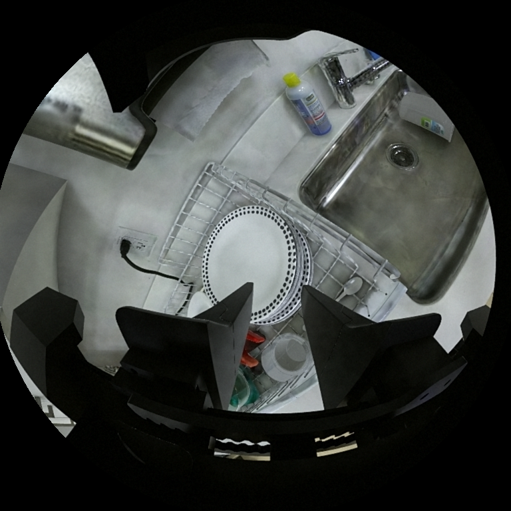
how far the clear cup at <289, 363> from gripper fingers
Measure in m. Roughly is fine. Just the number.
0.32

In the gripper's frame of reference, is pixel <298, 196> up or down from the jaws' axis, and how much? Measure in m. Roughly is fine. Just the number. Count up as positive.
0.06

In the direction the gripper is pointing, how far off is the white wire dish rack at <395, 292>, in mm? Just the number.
52

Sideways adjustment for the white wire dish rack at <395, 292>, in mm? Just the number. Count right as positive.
148

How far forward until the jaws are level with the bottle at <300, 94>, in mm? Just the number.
292

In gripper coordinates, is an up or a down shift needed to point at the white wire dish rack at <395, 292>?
down

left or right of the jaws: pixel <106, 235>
left

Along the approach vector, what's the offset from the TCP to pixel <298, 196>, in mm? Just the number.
366

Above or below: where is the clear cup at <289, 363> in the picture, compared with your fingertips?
below

